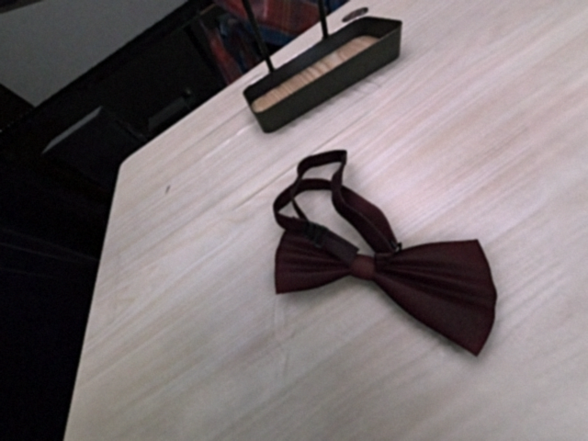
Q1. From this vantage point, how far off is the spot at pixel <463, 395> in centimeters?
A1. 8.4 cm

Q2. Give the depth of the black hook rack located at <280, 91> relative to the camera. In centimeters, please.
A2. 28.2 cm

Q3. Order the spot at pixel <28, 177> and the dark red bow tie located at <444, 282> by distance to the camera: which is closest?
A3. the dark red bow tie located at <444, 282>

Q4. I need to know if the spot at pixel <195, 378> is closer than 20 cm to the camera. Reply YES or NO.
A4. YES

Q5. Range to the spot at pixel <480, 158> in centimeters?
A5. 13.4 cm

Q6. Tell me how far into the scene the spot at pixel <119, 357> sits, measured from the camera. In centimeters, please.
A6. 15.8 cm

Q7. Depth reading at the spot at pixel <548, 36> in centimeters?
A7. 16.8 cm

